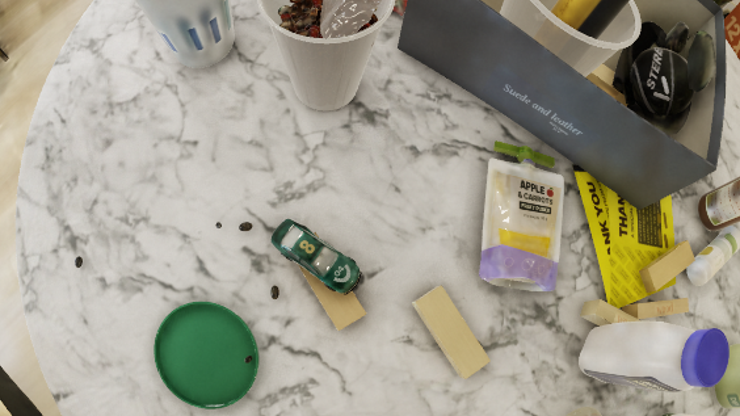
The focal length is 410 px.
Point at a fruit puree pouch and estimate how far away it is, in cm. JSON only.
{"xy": [533, 202], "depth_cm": 32.8}
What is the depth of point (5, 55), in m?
1.137
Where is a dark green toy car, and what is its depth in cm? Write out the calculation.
Location: (298, 242)
Endpoints: (275, 228), (356, 285)
Size in the image = √((356 - 275)² + (285 - 228)²) = 99 px
Physical size ≈ 7.3 cm
Distance = focal length × physical size / size in the image = 410 × 7.3 / 99 = 30.2 cm
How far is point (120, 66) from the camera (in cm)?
36.4
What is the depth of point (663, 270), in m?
0.324
